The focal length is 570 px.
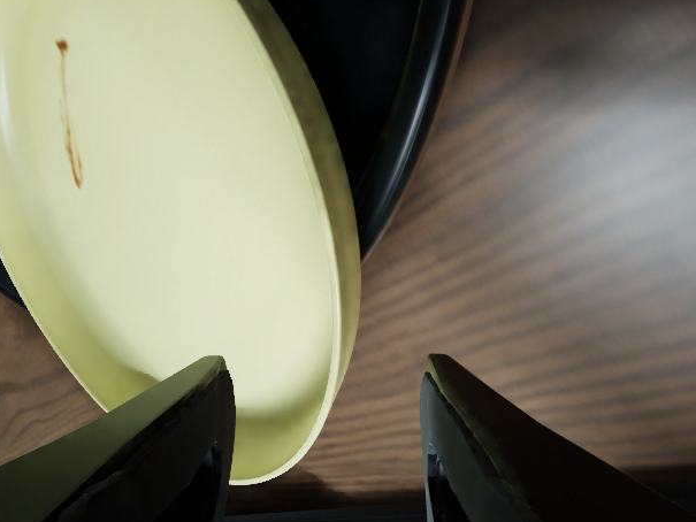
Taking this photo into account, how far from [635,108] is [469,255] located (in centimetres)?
5.5

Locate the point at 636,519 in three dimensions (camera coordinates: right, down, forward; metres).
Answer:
(0.020, 0.018, 0.040)

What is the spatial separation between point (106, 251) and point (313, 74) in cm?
11.6

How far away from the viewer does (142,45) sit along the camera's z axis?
15.6 centimetres

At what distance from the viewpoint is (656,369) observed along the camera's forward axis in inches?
5.61

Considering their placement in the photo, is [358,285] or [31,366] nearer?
[358,285]

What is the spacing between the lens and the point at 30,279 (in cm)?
23.6

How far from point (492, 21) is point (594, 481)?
3.96 inches

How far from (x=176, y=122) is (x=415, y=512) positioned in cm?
17.1

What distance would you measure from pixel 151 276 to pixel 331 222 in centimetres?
11.0

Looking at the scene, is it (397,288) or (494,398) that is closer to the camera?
(494,398)

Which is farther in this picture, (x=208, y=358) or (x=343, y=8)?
(x=343, y=8)

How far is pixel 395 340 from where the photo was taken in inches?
7.37

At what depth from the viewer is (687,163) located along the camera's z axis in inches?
4.50

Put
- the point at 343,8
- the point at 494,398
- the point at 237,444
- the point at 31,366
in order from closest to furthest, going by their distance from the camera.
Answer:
1. the point at 494,398
2. the point at 343,8
3. the point at 237,444
4. the point at 31,366

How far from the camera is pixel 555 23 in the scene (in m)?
0.11

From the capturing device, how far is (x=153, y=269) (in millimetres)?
198

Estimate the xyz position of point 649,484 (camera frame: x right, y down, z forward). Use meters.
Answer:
(0.086, 0.064, 0.163)

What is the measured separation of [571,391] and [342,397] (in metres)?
0.09

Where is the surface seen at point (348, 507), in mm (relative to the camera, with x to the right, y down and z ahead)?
(0, 115, 265)

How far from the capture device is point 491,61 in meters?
0.12

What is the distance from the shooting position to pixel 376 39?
0.13 m

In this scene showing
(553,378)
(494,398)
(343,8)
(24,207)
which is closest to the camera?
(494,398)
